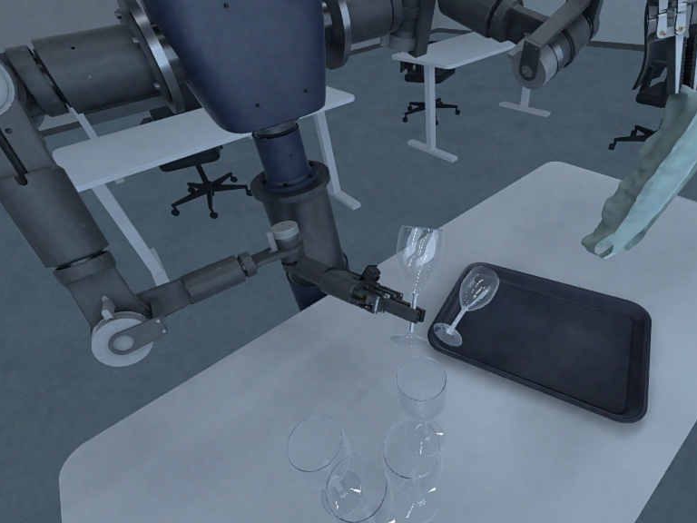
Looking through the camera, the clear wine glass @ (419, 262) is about 56.0 cm away.
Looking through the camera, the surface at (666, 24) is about 39.2 cm away.
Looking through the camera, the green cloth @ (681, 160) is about 42.9 cm away.
